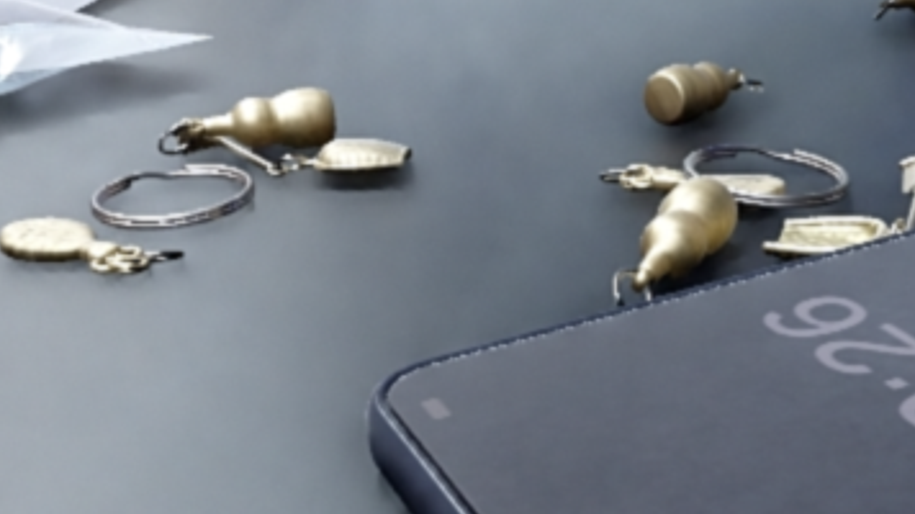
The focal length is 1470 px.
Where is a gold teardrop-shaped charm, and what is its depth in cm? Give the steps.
Pixel: (52, 240)
Opposite edges: (0, 232), (166, 260)
Apparent size = √((166 - 0)² + (260 - 232)²) = 168 px
True size ≈ 2.9 cm
Distance from the camera = focal length · true size / apparent size = 1470 · 2.9 / 168 = 25.4 cm
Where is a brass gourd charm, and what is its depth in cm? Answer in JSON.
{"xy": [677, 83], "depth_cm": 27.8}
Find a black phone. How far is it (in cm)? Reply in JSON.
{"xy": [852, 445], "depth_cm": 15.3}
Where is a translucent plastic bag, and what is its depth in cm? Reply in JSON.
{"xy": [6, 34], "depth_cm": 30.4}
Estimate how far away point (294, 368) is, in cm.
20.0
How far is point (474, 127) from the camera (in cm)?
29.3
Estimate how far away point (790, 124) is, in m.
0.284
